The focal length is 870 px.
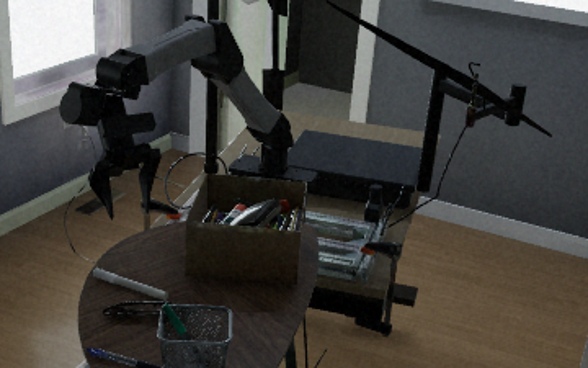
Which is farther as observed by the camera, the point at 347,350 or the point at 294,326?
the point at 347,350

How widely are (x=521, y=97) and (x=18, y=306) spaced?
2.02m

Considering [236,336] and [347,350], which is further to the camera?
[347,350]

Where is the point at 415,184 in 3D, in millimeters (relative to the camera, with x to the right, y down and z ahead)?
(322, 0, 2309)

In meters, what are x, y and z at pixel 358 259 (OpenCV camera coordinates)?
(0.149, 0.173, 2.006)

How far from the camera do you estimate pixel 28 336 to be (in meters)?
3.00

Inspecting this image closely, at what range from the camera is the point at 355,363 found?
9.827 ft

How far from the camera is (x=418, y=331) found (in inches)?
126.77

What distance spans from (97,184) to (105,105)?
13.9 centimetres

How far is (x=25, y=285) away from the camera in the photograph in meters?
3.31

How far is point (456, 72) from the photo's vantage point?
1.85 meters

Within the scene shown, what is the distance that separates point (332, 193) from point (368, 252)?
38.3cm

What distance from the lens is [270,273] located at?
1528mm

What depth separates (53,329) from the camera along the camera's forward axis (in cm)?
305.1

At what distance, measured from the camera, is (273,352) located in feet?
4.36

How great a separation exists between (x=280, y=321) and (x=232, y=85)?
1.844 feet
